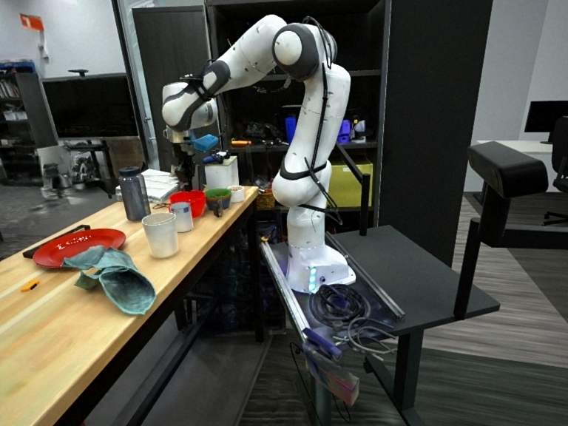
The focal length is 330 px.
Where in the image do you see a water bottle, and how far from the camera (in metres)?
(132, 197), 1.252 metres

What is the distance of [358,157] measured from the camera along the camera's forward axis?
2.13 m

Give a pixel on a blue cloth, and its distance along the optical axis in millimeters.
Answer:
(134, 291), 841 millimeters

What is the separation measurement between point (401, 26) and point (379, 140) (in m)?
0.57

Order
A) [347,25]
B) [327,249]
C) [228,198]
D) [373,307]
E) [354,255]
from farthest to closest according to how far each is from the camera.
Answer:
1. [347,25]
2. [228,198]
3. [354,255]
4. [327,249]
5. [373,307]

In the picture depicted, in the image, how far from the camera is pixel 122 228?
4.039 ft

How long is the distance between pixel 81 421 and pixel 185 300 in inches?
72.89

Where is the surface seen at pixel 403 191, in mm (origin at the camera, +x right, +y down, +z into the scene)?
(695, -127, 1927)

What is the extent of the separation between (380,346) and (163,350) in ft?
4.26

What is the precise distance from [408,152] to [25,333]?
178.6 cm

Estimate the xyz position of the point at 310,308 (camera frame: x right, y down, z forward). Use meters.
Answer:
(0.075, 0.263, 0.916)

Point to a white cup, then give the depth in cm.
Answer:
(160,237), 97.9 cm

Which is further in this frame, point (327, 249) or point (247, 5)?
point (247, 5)

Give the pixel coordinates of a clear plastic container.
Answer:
(157, 216)

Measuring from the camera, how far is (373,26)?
1.98m

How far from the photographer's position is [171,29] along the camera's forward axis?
1.69 metres

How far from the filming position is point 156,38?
171.7 centimetres

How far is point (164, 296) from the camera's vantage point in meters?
0.88

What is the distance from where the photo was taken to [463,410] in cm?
157.0

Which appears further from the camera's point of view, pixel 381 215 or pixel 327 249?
pixel 381 215

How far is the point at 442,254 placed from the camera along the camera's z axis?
6.388ft
